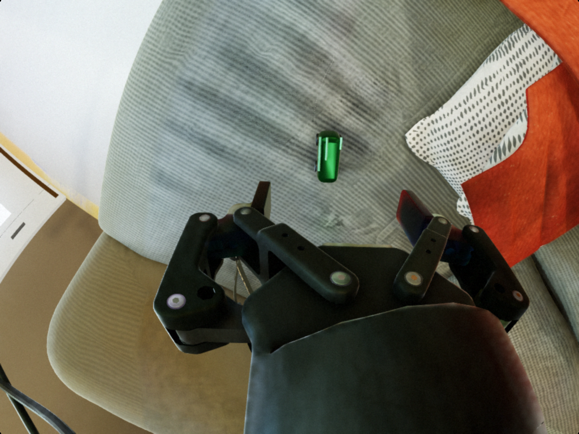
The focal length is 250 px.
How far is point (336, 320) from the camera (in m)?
0.067
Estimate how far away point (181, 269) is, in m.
0.079
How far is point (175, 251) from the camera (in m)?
0.087
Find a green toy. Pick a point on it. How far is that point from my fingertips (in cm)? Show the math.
Where the fingertips would meet: at (335, 188), depth: about 16.8 cm
Green toy: at (328, 142), depth: about 24.7 cm
Ahead = object depth - fingertip depth = 24.7 - 16.8 = 7.9 cm
Right of the fingertips: about 0.9 cm
Down from the fingertips: about -5.7 cm
Total distance = sqrt(ahead^2 + right^2 + down^2) = sqrt(7.9^2 + 0.9^2 + (-5.7)^2) = 9.8 cm
